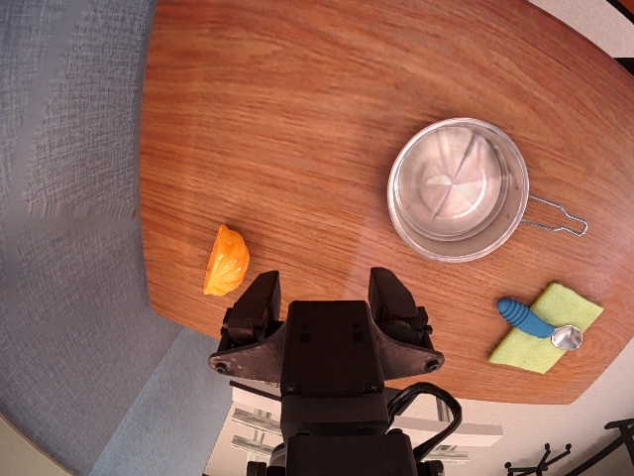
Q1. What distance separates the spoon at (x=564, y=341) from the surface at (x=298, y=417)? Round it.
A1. Approx. 33 cm

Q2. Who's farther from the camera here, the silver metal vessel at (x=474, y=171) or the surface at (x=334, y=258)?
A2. The surface at (x=334, y=258)

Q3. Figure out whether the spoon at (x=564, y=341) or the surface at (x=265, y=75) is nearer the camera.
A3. The surface at (x=265, y=75)

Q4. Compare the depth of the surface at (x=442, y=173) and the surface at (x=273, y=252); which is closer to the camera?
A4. The surface at (x=442, y=173)

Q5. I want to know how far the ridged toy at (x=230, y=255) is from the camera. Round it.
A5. Approx. 21 cm

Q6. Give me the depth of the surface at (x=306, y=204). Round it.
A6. Approx. 23 cm

